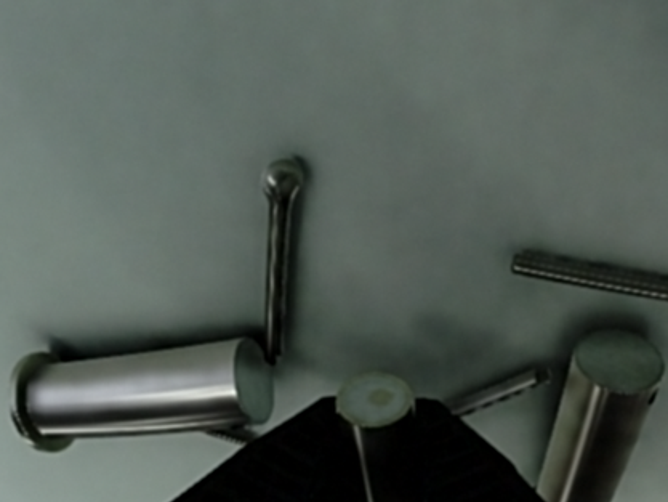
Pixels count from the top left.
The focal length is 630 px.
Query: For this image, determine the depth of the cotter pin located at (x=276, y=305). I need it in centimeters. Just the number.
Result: 13.0
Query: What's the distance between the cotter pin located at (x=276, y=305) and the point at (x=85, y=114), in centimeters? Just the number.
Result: 5.3
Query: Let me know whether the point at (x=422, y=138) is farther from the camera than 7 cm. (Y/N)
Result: Y
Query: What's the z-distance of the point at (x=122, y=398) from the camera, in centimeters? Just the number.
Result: 13.7
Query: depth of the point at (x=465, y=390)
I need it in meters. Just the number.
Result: 0.145
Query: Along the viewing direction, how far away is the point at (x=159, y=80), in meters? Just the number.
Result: 0.108
